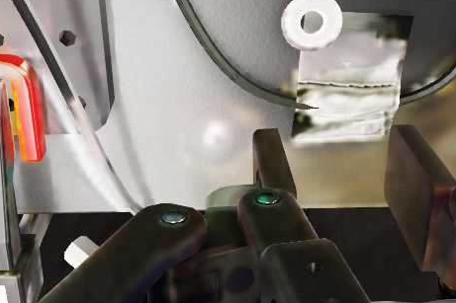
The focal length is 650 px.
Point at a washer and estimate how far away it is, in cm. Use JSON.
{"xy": [290, 24], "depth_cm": 24.0}
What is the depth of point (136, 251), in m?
0.11
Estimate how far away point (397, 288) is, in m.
0.39
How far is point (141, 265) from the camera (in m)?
0.11
